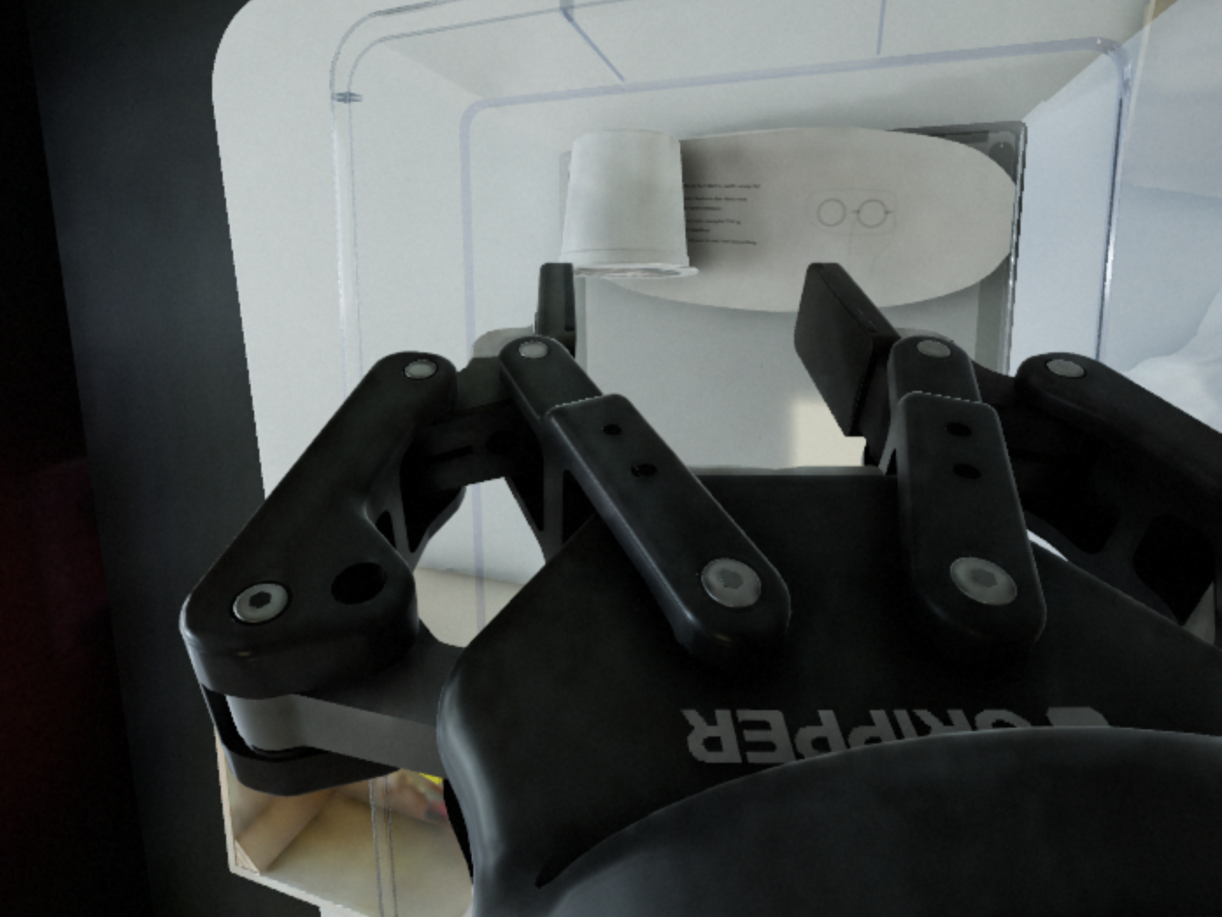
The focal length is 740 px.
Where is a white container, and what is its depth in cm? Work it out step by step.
Position in the image: (612, 174)
Edge pixels: (628, 127), (628, 278)
Size in pixels = 278 - 127 = 151 px
Real size: about 5.0 cm
Distance = focal length * real size / size in pixels = 740 * 5.0 / 151 = 24.5 cm
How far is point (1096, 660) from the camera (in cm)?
7.4
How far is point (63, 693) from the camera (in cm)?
81.6
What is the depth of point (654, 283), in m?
0.28
